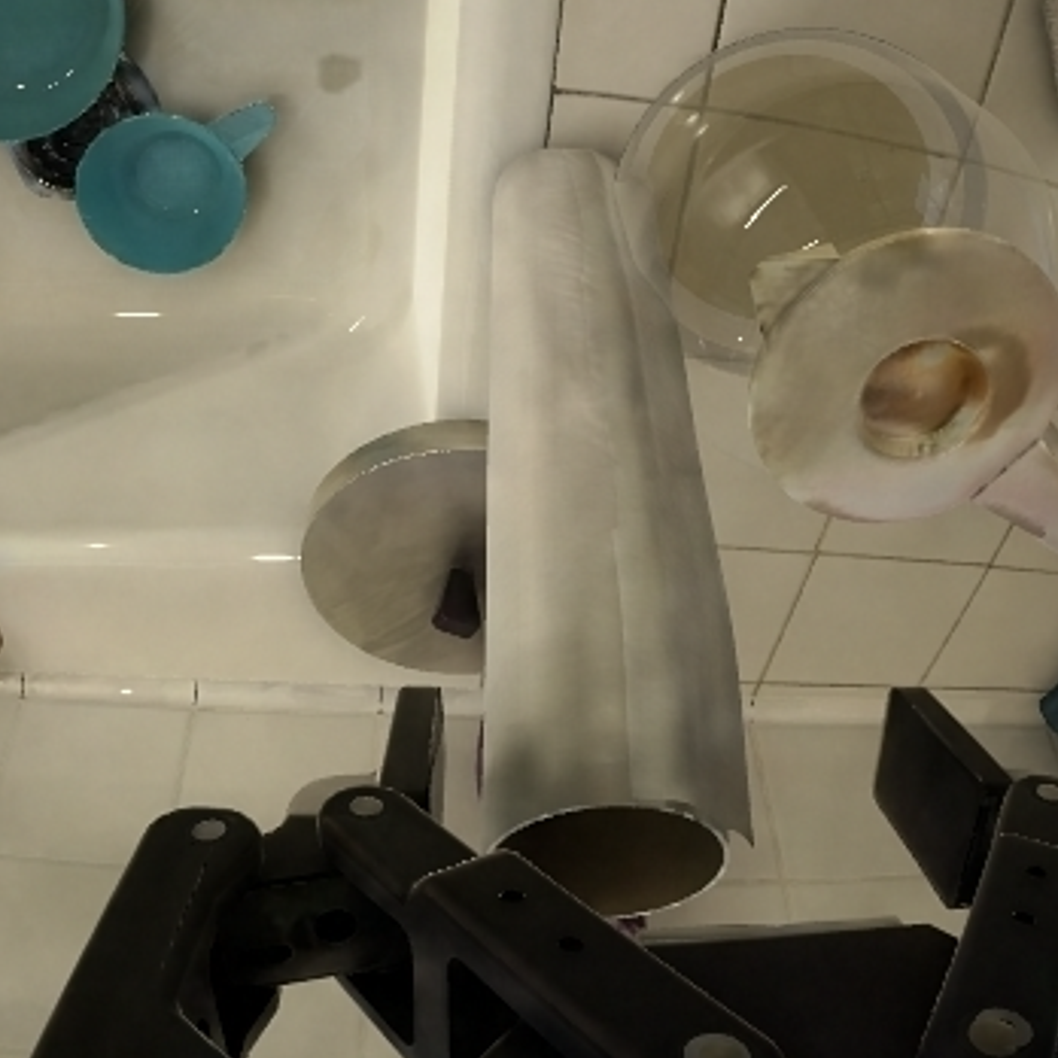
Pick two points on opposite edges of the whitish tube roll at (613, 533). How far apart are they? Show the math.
Physical size ≈ 4.9 cm
Endpoints: (487, 533), (713, 533)
Size in pixels = 713 − 487 = 226 px
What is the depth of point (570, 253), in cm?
27.1
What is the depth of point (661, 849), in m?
0.188
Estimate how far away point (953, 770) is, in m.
0.133
